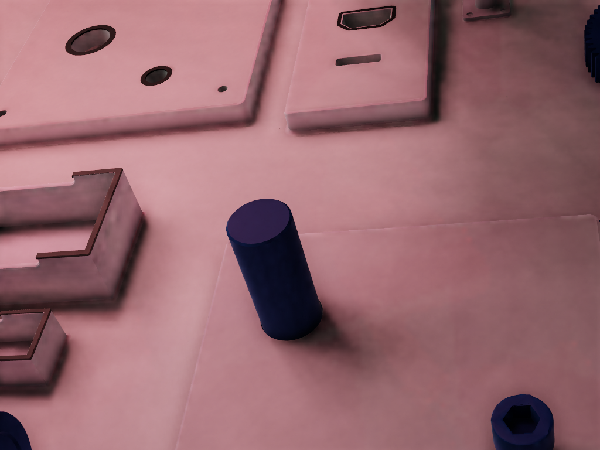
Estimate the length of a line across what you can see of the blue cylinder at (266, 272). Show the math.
Physical size ≈ 1.6 cm
Edge pixels: (244, 280), (306, 259)
Size in the image = √((306 − 244)² + (280 − 259)²) = 65 px
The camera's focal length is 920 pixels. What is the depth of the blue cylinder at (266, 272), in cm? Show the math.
Distance from the camera = focal length × physical size ÷ size in the image = 920 × 1.6 ÷ 65 = 22.6 cm
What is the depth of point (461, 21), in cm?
35.2
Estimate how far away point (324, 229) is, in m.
0.287
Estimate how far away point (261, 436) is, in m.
0.220
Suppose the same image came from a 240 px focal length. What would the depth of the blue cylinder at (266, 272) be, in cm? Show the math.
Distance from the camera = focal length × physical size ÷ size in the image = 240 × 1.6 ÷ 65 = 5.9 cm
